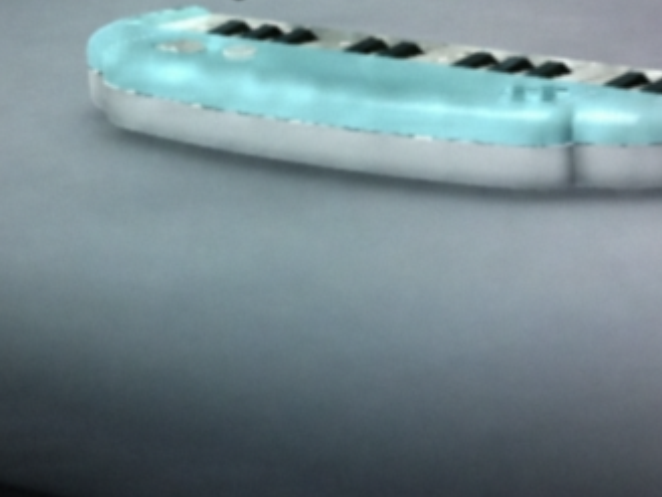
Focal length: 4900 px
distance camera the light blue toy keyboard seen at (x=163, y=57)
1.49 m
What's the depth of the surface at (x=35, y=1) in this frame?
1.73 m
Q: distance between the surface at (x=524, y=226) and the light blue toy keyboard seen at (x=163, y=57)?
0.17 m
What distance separates the surface at (x=83, y=411) from the surface at (x=262, y=278)?
0.13 m
Say the depth of the surface at (x=83, y=411).
1.20 m
How distant is the surface at (x=35, y=1) from the surface at (x=453, y=123)?
0.36 m
